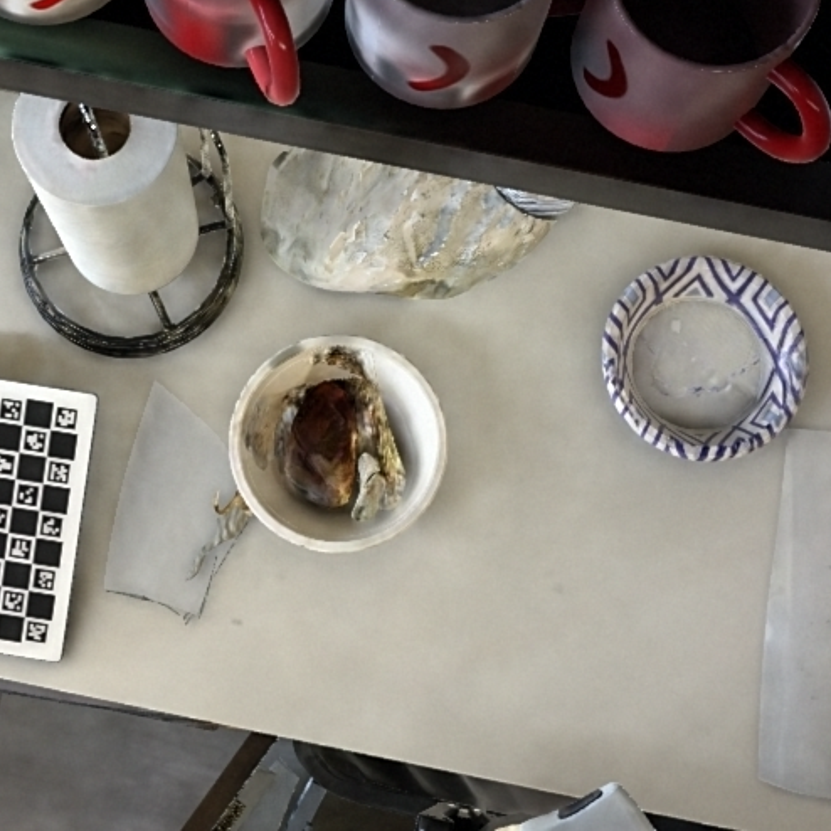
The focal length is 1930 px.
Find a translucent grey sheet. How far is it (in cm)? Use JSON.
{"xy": [182, 532], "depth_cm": 141.9}
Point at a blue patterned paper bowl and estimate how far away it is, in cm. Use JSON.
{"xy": [724, 352], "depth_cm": 145.0}
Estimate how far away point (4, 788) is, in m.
2.221
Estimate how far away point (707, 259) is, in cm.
142.5
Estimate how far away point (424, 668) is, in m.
1.404
